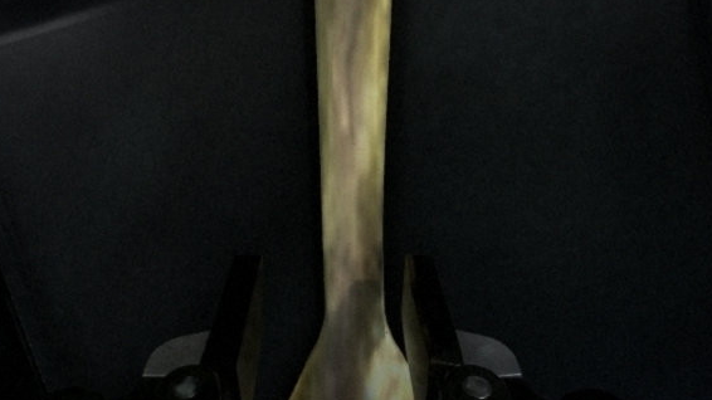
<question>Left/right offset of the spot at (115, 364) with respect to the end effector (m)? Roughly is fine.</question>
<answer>About 0.07 m left.</answer>
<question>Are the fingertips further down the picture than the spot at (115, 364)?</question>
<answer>No.</answer>
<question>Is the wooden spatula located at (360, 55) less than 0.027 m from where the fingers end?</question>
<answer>no</answer>
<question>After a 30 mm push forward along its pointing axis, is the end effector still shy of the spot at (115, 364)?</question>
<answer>no</answer>
